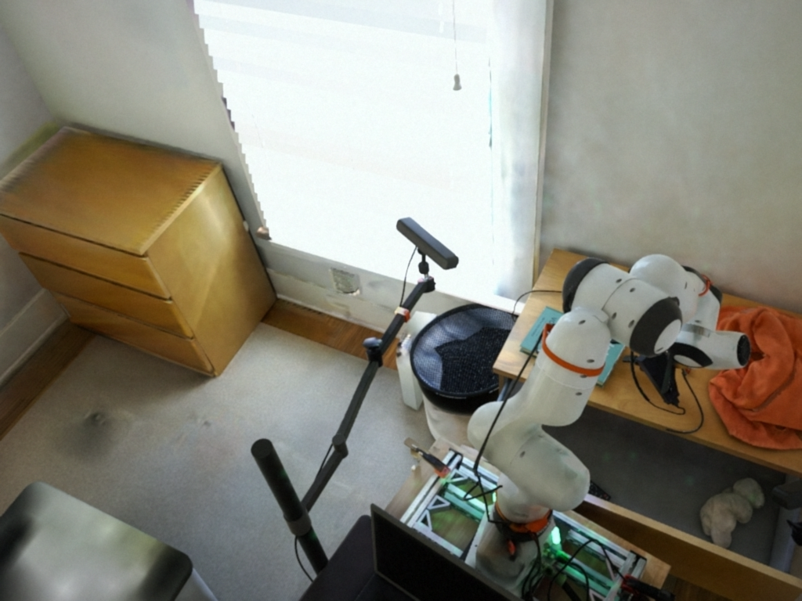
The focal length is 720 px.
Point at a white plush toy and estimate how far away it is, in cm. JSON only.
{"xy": [712, 517], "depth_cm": 176.1}
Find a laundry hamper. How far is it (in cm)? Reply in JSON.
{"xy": [451, 425], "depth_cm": 243.6}
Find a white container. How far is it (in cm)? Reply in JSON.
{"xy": [410, 381], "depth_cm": 258.4}
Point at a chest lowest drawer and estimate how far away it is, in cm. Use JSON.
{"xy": [142, 335], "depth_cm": 290.0}
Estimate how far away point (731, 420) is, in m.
1.715
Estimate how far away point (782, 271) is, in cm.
188.5
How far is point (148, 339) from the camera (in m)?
2.903
